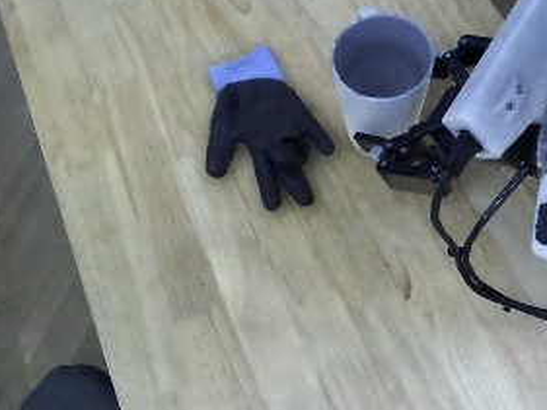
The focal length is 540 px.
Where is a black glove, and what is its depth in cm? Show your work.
Location: (281, 146)
Edge pixels: (206, 172), (305, 104)
Span in pixels = sqrt((305 - 206)**2 + (172 - 104)**2) = 120 px
True span ~ 12.2 cm
Depth = focal length * true span / span in pixels = 540 * 12.2 / 120 = 54.9 cm
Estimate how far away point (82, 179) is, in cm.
56.3
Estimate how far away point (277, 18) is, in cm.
61.3
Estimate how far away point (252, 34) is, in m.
0.61
